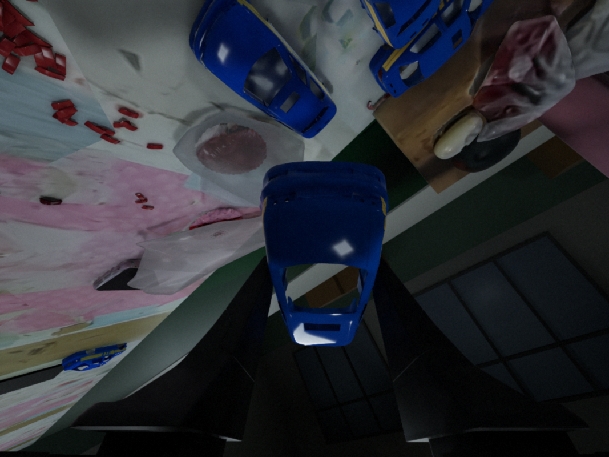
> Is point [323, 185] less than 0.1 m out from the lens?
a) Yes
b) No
a)
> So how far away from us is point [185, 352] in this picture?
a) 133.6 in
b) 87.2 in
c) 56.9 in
c)
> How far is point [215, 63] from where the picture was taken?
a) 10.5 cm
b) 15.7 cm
b)
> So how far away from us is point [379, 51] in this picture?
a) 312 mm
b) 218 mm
b)
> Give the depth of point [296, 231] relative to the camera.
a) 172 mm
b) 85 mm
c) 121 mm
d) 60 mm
b)
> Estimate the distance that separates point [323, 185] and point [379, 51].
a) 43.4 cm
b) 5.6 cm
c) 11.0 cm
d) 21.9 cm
d)
